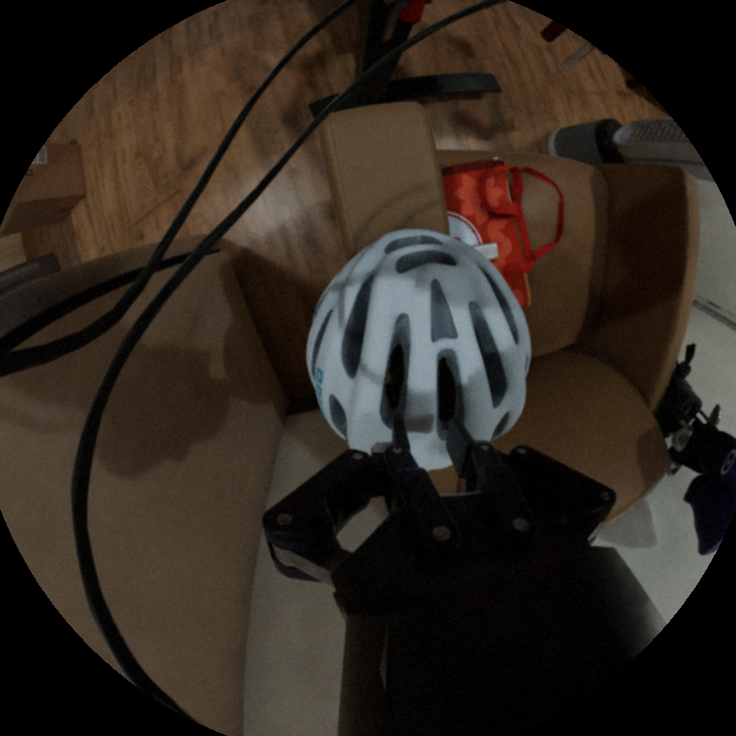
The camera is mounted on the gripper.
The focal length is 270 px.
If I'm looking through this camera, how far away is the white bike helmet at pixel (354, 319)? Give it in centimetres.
Estimated at 18cm.

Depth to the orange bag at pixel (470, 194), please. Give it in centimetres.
37cm.

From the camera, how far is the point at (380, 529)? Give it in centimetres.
It's 8cm away.

